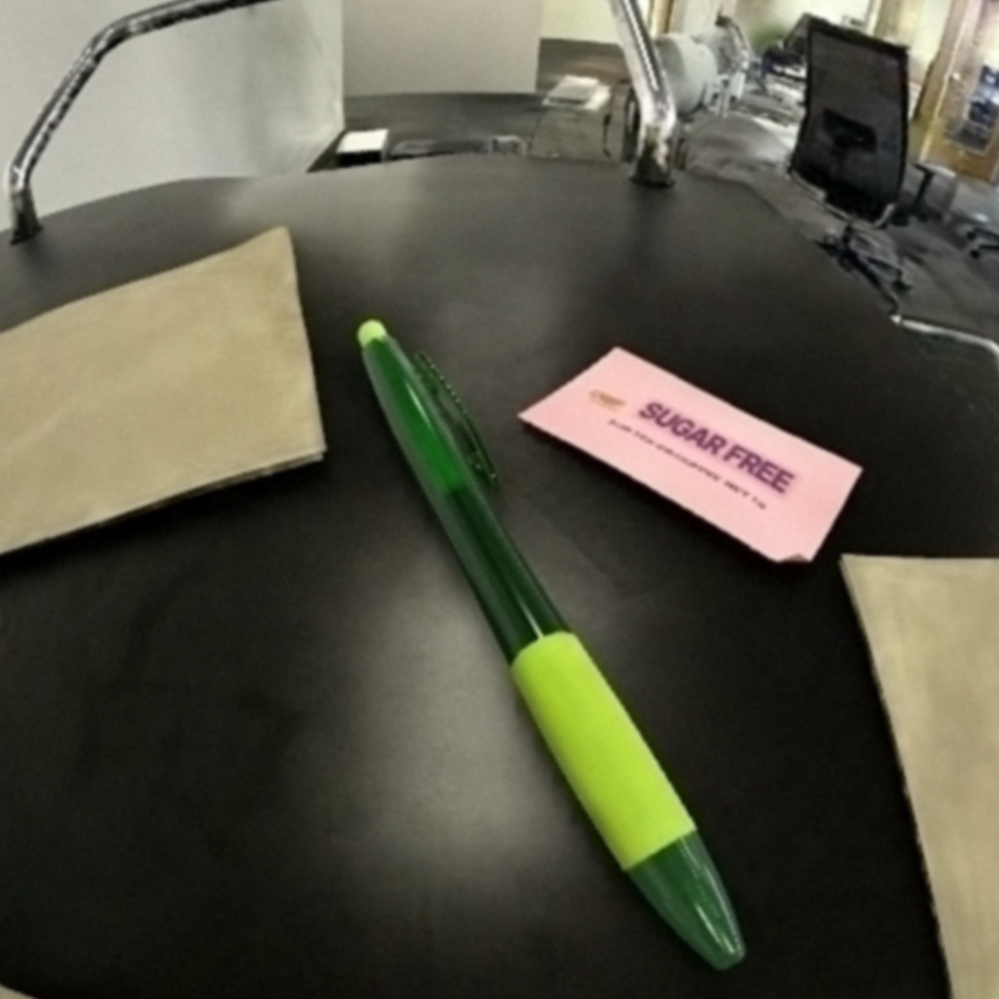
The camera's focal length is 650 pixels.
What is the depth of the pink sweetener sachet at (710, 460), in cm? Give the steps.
True size ≈ 6.1 cm
Edge pixels: (563, 387), (833, 522)
Apparent size = √((833 − 563)² + (522 − 387)²) = 302 px
Depth = focal length × true size ÷ apparent size = 650 × 6.1 ÷ 302 = 13.1 cm
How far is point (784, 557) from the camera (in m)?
0.107
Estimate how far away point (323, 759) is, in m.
0.080
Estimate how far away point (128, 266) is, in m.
0.166
